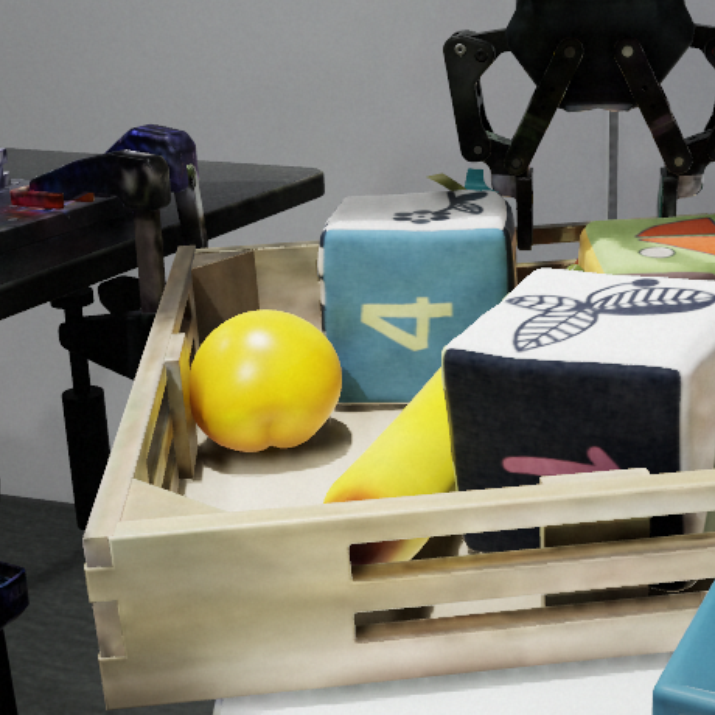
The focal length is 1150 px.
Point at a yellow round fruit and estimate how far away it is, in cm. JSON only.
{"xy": [247, 398], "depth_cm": 43.6}
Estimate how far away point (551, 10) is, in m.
0.519
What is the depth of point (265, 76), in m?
1.651
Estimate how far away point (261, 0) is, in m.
1.615
